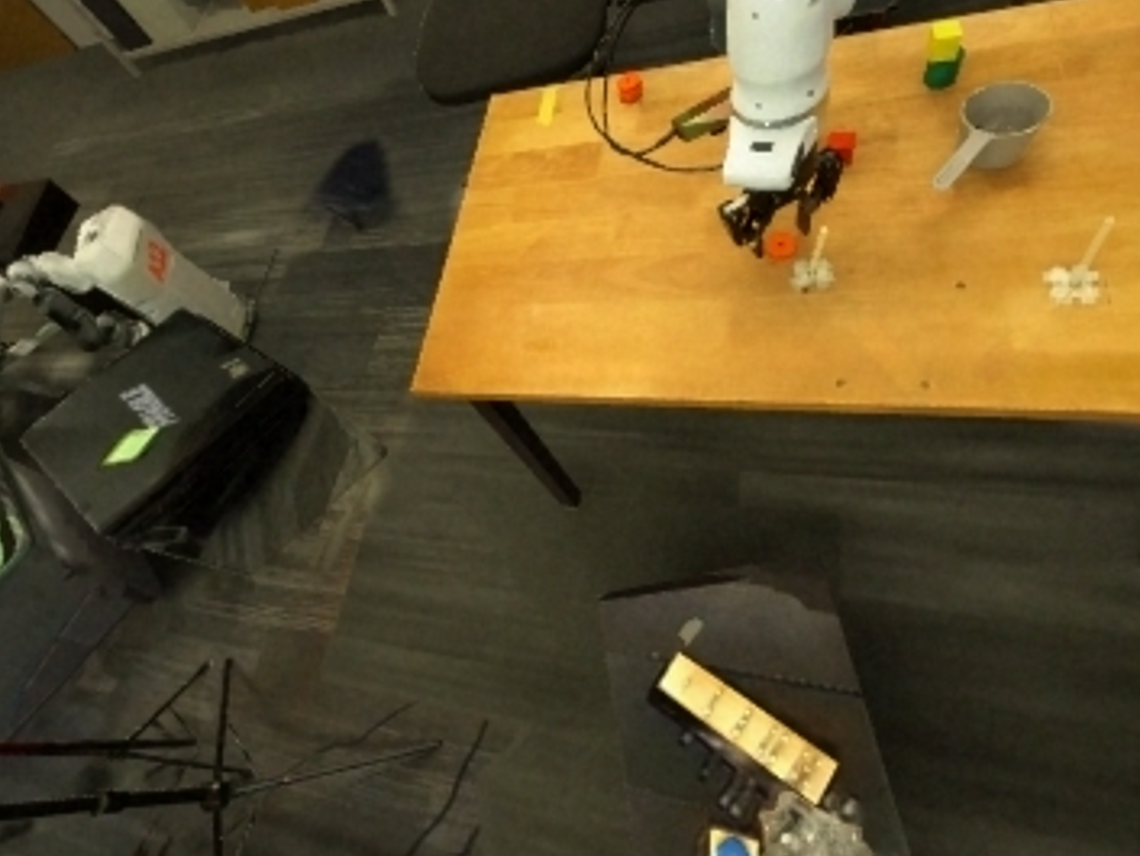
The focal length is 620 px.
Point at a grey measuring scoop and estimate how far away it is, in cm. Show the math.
Location: (996, 108)
Edges: (959, 119), (1016, 157)
Apparent size = sqrt((1016 - 959)**2 + (157 - 119)**2) = 69 px
True size ~ 7.8 cm
Distance = focal length * true size / apparent size = 620 * 7.8 / 69 = 70.1 cm
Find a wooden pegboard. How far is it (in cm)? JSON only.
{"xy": [750, 725], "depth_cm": 78.9}
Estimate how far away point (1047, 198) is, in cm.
71.4
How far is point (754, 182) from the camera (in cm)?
60.4
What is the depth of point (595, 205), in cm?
93.4
